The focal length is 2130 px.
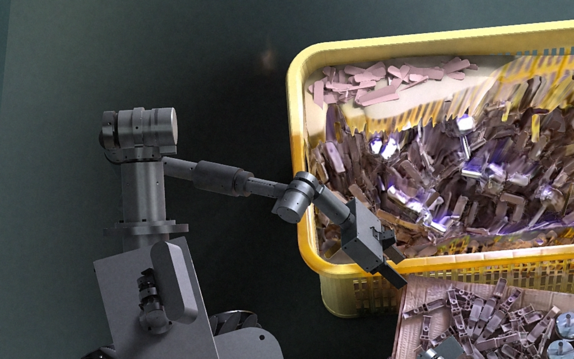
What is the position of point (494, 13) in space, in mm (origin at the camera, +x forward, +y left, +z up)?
(5425, -527, 423)

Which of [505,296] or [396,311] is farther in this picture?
[396,311]

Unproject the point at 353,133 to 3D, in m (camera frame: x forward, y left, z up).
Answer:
(4.897, -0.153, 0.105)

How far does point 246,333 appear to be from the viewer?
4786 millimetres

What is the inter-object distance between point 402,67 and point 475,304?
632 mm

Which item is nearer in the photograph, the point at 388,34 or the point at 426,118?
the point at 426,118

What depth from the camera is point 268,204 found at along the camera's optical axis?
5248mm

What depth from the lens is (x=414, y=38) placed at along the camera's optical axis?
16.416ft

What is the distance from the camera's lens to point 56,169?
209.82 inches

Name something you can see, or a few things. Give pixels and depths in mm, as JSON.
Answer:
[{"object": "loose mauve clip", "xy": [408, 314], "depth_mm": 4738}]

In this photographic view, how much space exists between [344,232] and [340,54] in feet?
2.43

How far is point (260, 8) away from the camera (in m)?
5.48

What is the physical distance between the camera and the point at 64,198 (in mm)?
5294

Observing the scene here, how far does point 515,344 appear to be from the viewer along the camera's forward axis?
4669mm

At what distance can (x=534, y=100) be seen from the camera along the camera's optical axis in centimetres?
501.4

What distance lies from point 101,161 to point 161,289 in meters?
1.55

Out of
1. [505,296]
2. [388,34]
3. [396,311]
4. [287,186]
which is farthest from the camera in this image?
[388,34]

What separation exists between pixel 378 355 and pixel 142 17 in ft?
3.64
